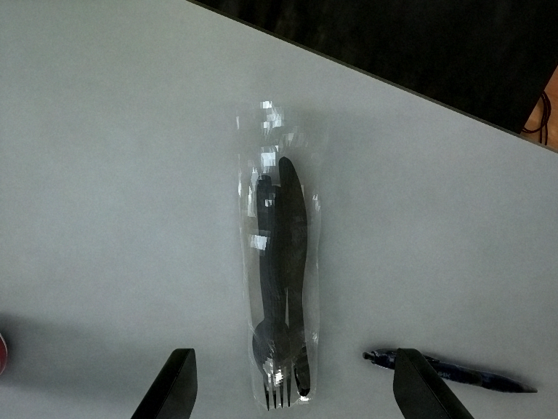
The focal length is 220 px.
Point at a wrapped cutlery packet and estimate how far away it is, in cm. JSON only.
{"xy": [293, 217], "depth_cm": 13.1}
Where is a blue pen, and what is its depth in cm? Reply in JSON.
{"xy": [497, 385], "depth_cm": 16.5}
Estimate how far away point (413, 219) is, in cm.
15.4
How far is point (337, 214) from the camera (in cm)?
15.4
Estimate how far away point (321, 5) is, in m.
0.317
